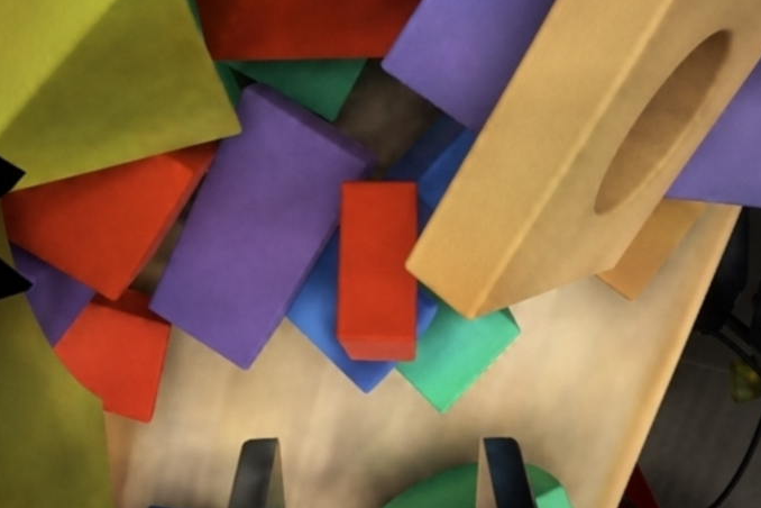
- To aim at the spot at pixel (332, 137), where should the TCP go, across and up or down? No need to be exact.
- left: 0.01 m, up: 0.04 m
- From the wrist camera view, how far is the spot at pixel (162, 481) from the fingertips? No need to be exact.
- 0.16 m
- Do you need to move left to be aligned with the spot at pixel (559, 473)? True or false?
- false
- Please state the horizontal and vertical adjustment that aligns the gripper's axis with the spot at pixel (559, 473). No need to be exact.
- right: 0.07 m, down: 0.10 m
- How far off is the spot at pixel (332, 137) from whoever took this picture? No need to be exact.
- 0.19 m
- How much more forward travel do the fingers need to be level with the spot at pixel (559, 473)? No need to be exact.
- 0.11 m
